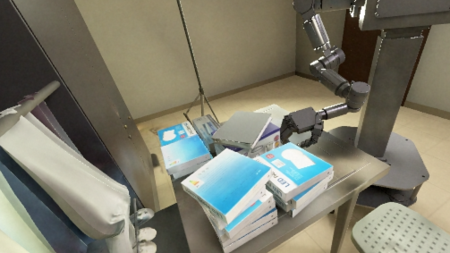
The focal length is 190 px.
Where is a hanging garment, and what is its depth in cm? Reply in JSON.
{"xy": [78, 196], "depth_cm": 46.8}
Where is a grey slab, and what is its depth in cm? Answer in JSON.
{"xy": [245, 124], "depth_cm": 71.3}
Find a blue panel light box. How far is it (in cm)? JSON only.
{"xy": [182, 156], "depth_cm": 79.6}
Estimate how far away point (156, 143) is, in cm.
235.8
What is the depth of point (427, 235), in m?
0.684
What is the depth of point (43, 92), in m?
0.575
